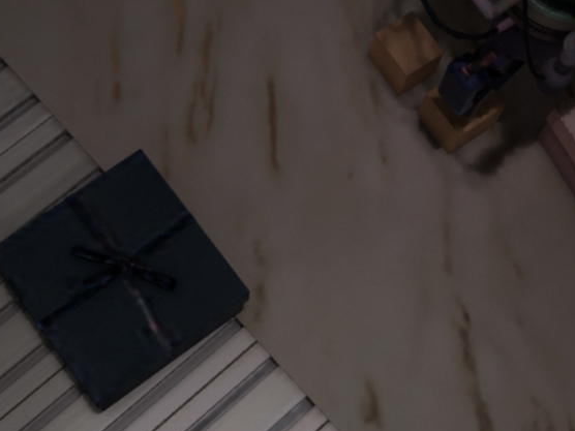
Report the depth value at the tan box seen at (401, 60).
It's about 113.0cm away.
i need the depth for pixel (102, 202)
Around 104.5cm.
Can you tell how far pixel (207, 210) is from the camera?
It's 112.4cm away.
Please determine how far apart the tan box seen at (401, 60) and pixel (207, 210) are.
Approximately 21.4cm.
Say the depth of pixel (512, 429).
Roughly 108.8cm.
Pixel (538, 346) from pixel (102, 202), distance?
Somewhere around 39.0cm.
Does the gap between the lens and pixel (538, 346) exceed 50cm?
Yes
